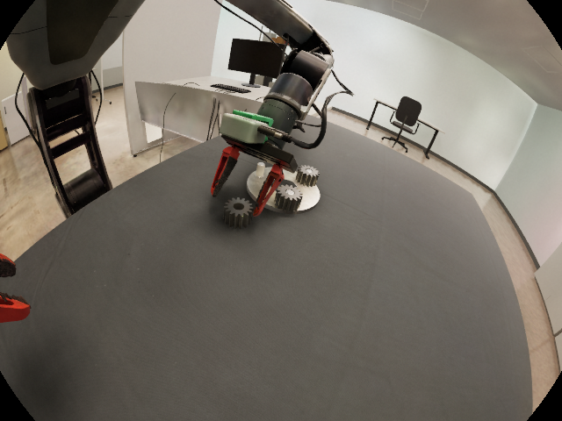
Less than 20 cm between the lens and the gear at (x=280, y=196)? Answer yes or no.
No.
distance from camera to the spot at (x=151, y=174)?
37.0 cm.
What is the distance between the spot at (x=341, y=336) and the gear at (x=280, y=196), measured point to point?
21.5 cm.
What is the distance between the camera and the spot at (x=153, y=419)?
11.0 cm.
